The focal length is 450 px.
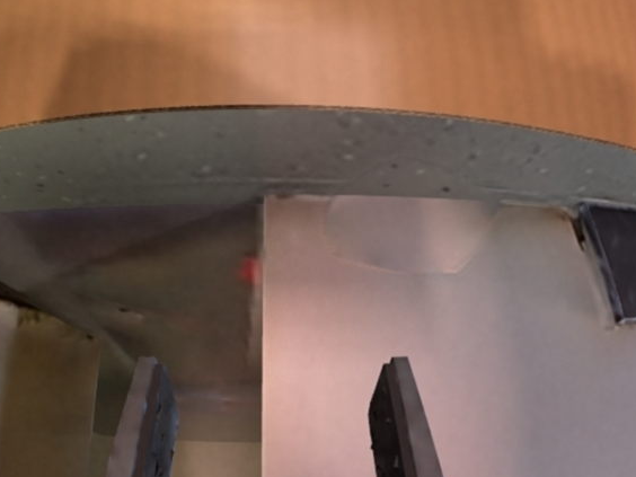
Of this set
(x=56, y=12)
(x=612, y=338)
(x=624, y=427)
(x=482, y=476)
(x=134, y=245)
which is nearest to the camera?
(x=56, y=12)

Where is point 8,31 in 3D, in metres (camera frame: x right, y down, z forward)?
(-0.089, -0.065, 0.103)

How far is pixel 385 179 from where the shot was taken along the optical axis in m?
0.47

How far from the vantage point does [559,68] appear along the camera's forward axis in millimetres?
120

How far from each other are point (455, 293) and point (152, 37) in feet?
1.30

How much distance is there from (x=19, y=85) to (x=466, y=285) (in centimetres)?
42.8

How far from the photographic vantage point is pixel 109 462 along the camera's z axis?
0.07 meters

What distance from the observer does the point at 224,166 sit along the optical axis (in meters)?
0.44

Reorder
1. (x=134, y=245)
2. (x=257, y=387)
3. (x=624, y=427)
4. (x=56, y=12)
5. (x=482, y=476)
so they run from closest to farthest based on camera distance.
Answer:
(x=56, y=12), (x=482, y=476), (x=624, y=427), (x=134, y=245), (x=257, y=387)

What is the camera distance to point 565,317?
17.37 inches

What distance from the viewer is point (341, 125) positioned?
0.40 metres

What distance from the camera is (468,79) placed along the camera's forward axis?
0.382 feet

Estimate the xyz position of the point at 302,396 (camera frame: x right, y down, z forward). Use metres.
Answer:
(-0.012, 0.136, 0.375)

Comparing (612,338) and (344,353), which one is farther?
(612,338)

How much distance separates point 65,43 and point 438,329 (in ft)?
1.29

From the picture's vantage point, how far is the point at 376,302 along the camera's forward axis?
429mm

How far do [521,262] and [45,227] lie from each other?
0.57 m

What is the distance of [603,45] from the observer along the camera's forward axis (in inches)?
4.83

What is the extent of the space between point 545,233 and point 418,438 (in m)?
0.48

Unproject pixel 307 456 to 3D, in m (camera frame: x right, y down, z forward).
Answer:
(-0.006, 0.181, 0.348)

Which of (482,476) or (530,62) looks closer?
(530,62)

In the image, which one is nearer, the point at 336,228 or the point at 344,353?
the point at 344,353

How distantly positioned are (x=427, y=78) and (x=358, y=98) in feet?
0.07
